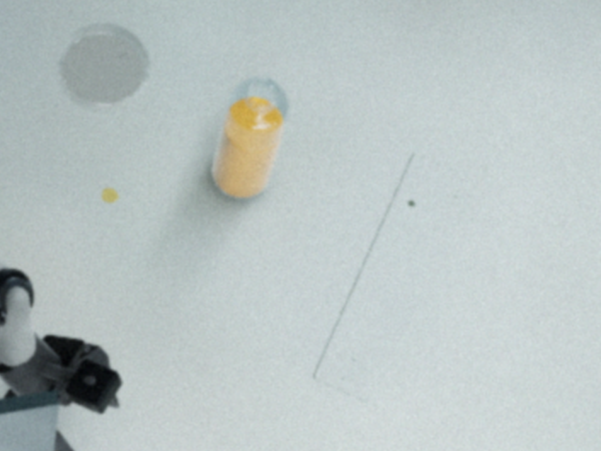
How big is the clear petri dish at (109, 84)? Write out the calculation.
Physical size ≈ 10.5 cm
Opposite edges: (57, 67), (151, 67)
Size in the image = 151 - 57 = 94 px
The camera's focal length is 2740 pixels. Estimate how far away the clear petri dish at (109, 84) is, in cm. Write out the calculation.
Depth = focal length × physical size / size in the image = 2740 × 10.5 / 94 = 306.1 cm
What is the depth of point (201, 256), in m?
3.001
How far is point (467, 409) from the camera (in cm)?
295.9
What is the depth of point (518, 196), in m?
3.075
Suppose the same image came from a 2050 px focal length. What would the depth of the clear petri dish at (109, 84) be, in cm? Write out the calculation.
Depth = focal length × physical size / size in the image = 2050 × 10.5 / 94 = 229.0 cm
